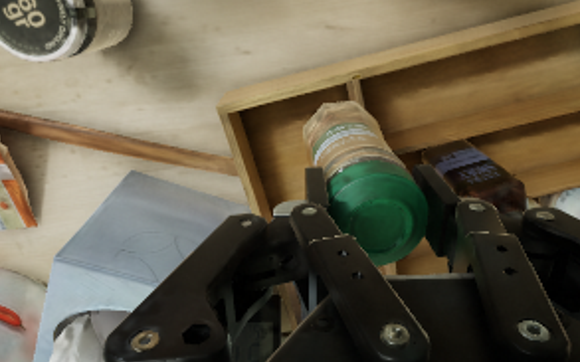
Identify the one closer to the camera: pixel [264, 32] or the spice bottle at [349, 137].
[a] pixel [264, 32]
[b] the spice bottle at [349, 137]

b

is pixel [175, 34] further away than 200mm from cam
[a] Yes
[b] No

a

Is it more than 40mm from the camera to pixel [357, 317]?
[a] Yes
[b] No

a

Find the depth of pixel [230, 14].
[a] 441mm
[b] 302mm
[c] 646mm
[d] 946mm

b

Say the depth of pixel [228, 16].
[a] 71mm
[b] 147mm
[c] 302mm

c

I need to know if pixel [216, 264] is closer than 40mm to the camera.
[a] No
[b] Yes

a

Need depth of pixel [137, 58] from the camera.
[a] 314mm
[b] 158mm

a

